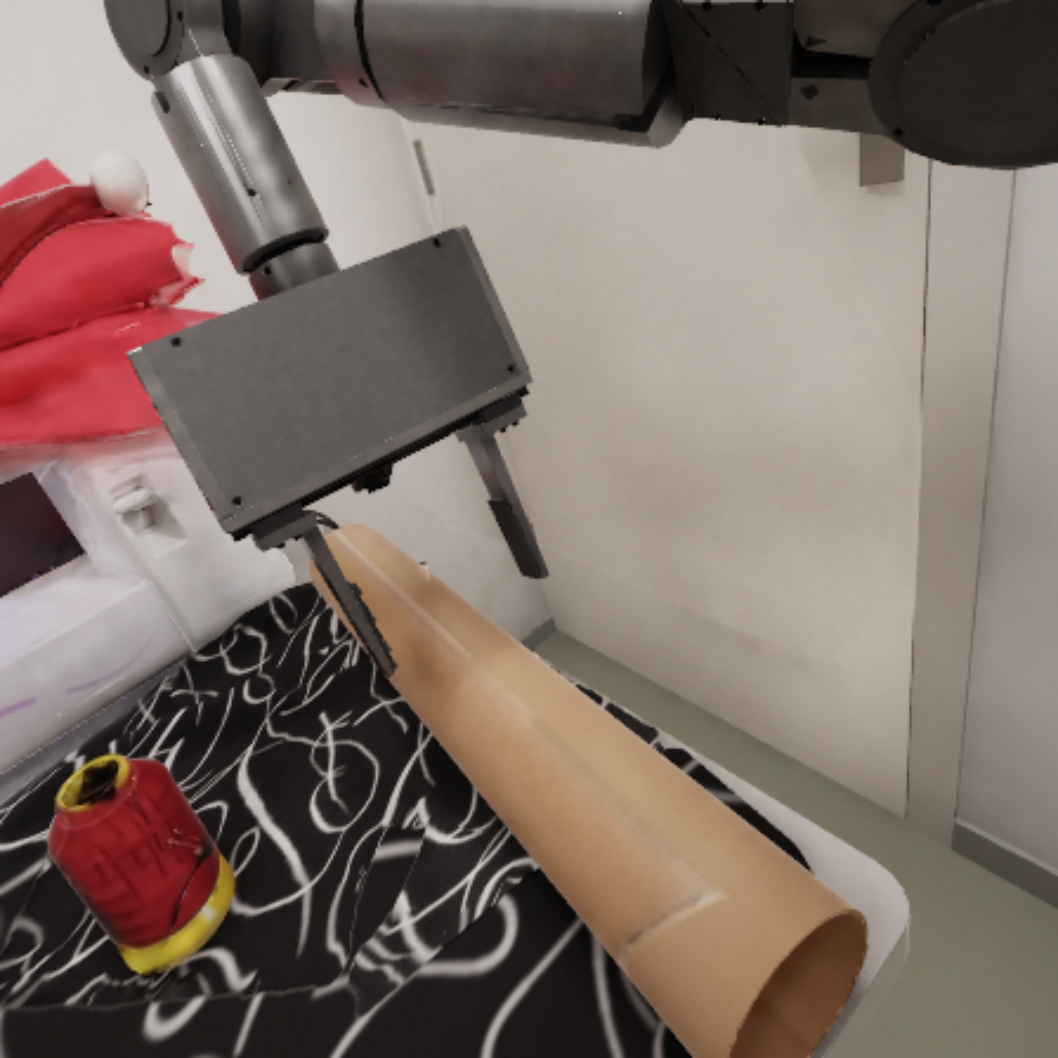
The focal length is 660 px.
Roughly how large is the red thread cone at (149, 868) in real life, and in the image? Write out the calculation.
True span: about 10.5 cm
Opposite edges: (78, 770), (203, 944)
Span in the image = sqrt((203 - 78)^2 + (944 - 770)^2) = 214 px
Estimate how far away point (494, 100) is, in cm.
24.3
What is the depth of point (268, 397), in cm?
28.3
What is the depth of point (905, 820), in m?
1.056
